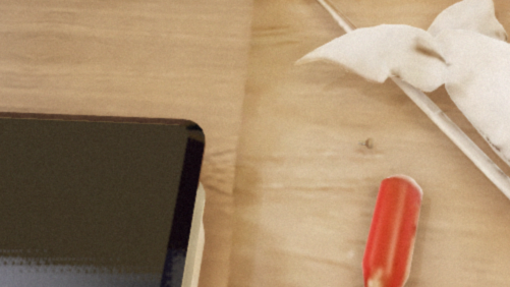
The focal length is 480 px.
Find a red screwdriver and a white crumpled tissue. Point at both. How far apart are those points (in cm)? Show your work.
Red screwdriver: at (382, 257), depth: about 15.3 cm
White crumpled tissue: at (502, 107), depth: about 17.3 cm
Difference across the image: about 6.7 cm
Depth difference = 17.3 - 15.3 = 2.0 cm
Straight-line distance = sqrt(difference across the image^2 + depth difference^2) = sqrt(6.7^2 + 2.0^2) = 7.0 cm
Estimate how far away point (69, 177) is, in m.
0.151
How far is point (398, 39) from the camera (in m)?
0.198
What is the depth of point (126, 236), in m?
0.139
